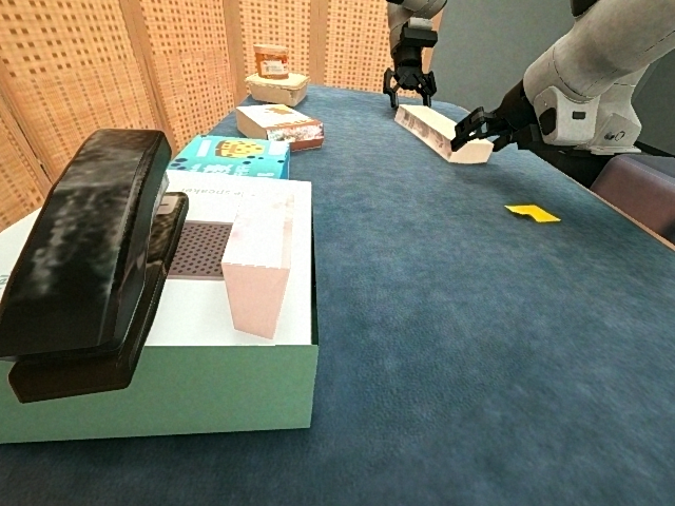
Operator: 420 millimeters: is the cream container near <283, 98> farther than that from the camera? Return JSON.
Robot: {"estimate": true}
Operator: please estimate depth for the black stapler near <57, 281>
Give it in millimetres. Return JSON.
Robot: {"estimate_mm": 98}
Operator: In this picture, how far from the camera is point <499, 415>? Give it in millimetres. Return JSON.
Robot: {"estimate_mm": 206}
